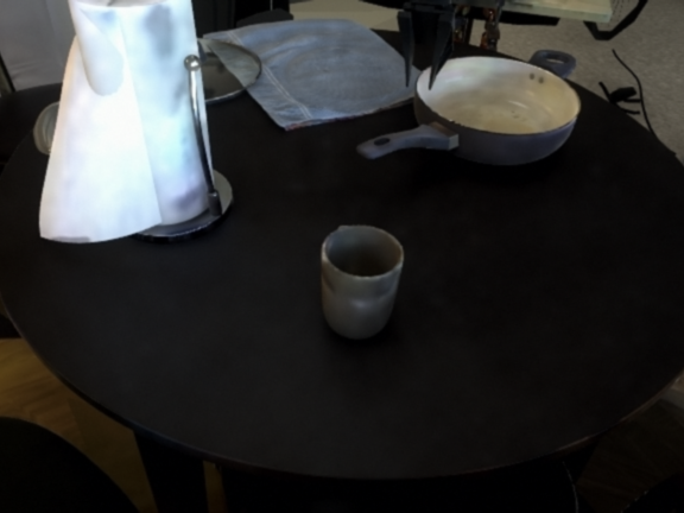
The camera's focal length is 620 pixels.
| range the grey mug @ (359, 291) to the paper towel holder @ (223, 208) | 29.4cm. |
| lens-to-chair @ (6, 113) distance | 155.3cm. |
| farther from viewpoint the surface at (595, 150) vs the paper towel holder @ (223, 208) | The surface at (595, 150). |
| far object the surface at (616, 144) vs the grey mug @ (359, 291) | The surface at (616, 144). |
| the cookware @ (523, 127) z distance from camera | 106.7cm. |
